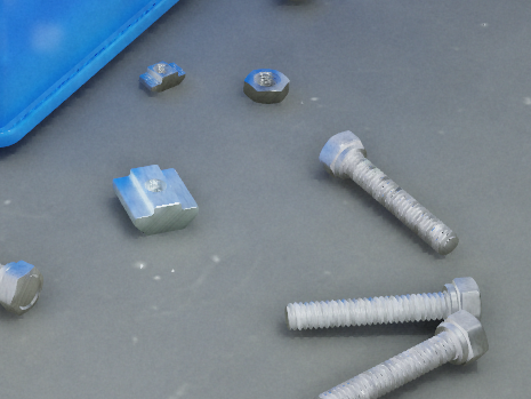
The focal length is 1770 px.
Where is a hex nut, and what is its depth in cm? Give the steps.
Position in the image: (273, 96)
Edge pixels: (243, 86), (288, 86)
Size in the image = 288 − 243 = 45 px
Real size ≈ 1.4 cm
Distance from the camera = focal length × real size ÷ size in the image = 1770 × 1.4 ÷ 45 = 55.1 cm
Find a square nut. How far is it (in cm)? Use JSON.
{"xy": [149, 204], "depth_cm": 48.6}
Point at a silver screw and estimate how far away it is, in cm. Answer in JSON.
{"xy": [347, 148], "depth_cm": 50.6}
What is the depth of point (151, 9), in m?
0.570
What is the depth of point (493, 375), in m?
0.446
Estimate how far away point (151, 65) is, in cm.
55.0
